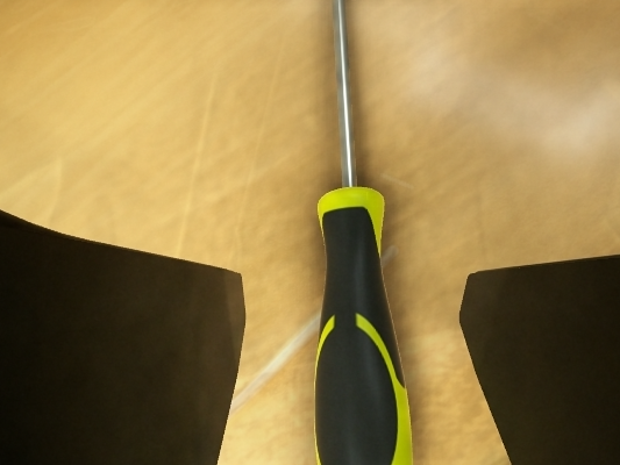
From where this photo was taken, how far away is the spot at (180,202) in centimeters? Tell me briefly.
It's roughly 17.0 cm from the lens.
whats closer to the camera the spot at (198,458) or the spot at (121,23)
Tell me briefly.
The spot at (198,458), I think.
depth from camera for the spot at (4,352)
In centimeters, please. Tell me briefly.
Looks like 2.6 cm.
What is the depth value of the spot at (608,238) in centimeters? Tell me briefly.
Maybe 16.0 cm.
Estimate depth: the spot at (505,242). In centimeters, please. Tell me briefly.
Around 16.2 cm.
